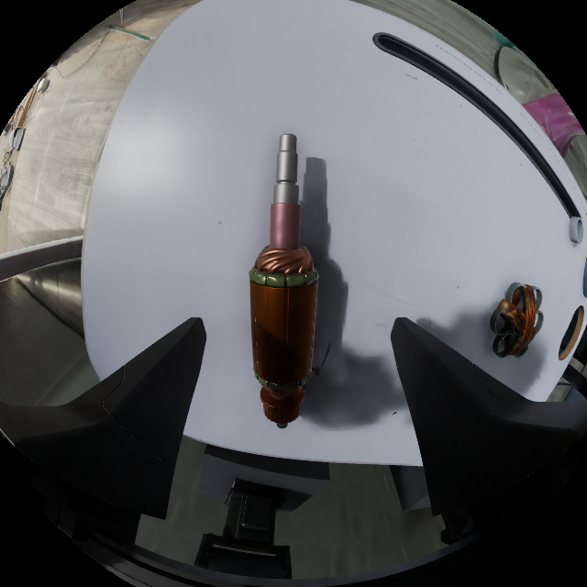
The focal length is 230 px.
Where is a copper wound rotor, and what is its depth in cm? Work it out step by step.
Pixel: (281, 353)
Edge pixels: (249, 281), (318, 281)
Apparent span = 318 - 249 = 69 px
Physical span ≈ 3.1 cm
Depth = focal length × physical span / apparent span = 230 × 3.1 / 69 = 10.3 cm
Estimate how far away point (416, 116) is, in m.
0.092
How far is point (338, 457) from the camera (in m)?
0.174
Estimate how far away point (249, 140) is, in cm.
10.1
